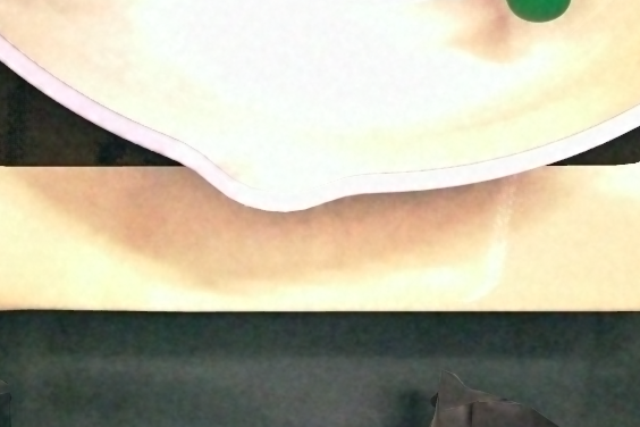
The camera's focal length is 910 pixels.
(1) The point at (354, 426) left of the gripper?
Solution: no
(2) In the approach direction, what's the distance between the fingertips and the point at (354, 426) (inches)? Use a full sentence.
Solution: Looking down the gripper's axis, the fingertips are behind the point at (354, 426) by 0.3 inches.
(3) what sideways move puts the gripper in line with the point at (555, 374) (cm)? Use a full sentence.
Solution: The off-center distance of the point at (555, 374) from the gripper centerline is 5.7 centimeters to the right.
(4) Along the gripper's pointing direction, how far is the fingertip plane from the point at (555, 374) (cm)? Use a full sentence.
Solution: Along where the gripper points, the separation between its tips and the point at (555, 374) is 1.0 centimeters.
